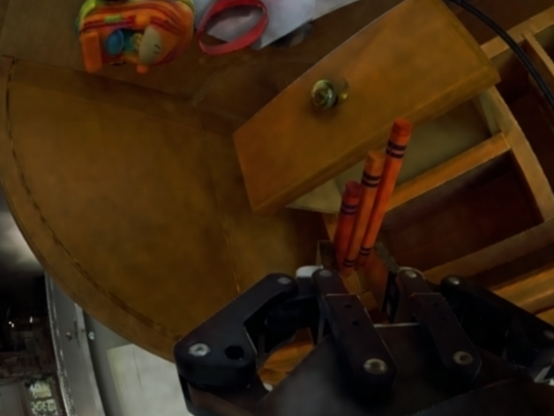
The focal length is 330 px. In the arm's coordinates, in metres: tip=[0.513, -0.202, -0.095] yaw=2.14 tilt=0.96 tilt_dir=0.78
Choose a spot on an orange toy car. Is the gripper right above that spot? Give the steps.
Orange toy car: pixel (153, 23)
Going straight down, the gripper lands at: (346, 252)
Gap right in the image ≈ -0.086 m
Gap up in the image ≈ -0.008 m, ignoring height (the point only appears above the landing spot because of the viewpoint)
Image right, in the arm's axes = (cos(yaw), sin(yaw)) = (cos(2.14), sin(2.14)) = (-0.539, 0.842)
Image up, in the arm's axes = (-sin(yaw), cos(yaw)) = (-0.842, -0.539)
Move = gap right × image right + gap up × image up = -0.086 × (-0.539, 0.842) + (-0.008) × (-0.842, -0.539) = (0.053, -0.068) m
Goal = tip + move = (0.513, -0.202) + (0.053, -0.068) = (0.566, -0.270) m
Length of the move = √(0.053² + (-0.068)²) = 0.086 m
Lined up (within 0.02 m)? 0.086 ≥ 0.02, so no
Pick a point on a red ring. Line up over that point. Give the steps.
Red ring: pixel (246, 37)
Going straight down, the gripper lands at: (346, 252)
Gap right in the image ≈ 0.002 m
Gap up in the image ≈ -0.077 m, ignoring height (the point only appears above the landing spot because of the viewpoint)
Image right, in the arm's axes = (cos(yaw), sin(yaw)) = (cos(2.14), sin(2.14)) = (-0.539, 0.842)
Image up, in the arm's axes = (-sin(yaw), cos(yaw)) = (-0.842, -0.539)
Move = gap right × image right + gap up × image up = 0.002 × (-0.539, 0.842) + (-0.077) × (-0.842, -0.539) = (0.064, 0.043) m
Goal = tip + move = (0.513, -0.202) + (0.064, 0.043) = (0.577, -0.159) m
Length of the move = √(0.064² + 0.043²) = 0.077 m
Lined up already (within 0.02 m)? 0.077 ≥ 0.02, so no
